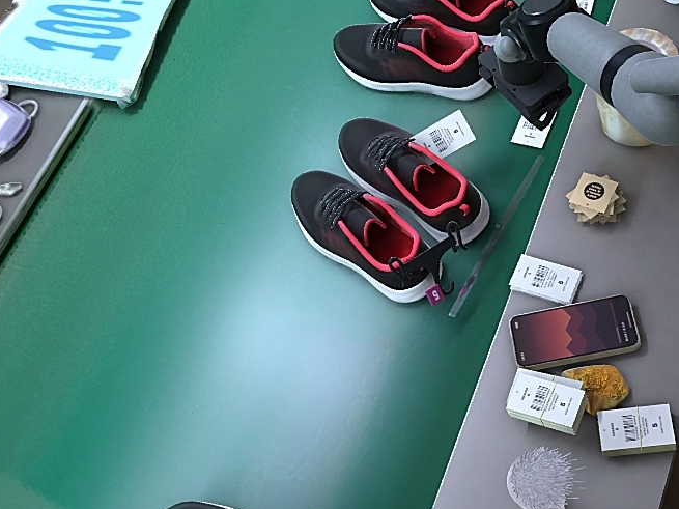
The real-world distance between the white barcode tag seen at (548, 274) and the spot at pixel (492, 456) is approximately twenty-four centimetres.
The extra depth of the spot at pixel (47, 461) over the spot at pixel (525, 74) is twenty centimetres.
Of the spot at pixel (271, 334) and the spot at pixel (590, 505), the camera is closer to the spot at pixel (590, 505).
A straight line from the spot at pixel (408, 405) to the spot at pixel (590, 505) would be twenty-six centimetres long.
Between the spot at pixel (530, 189) and the spot at pixel (47, 461), the distance is seventy-four centimetres.
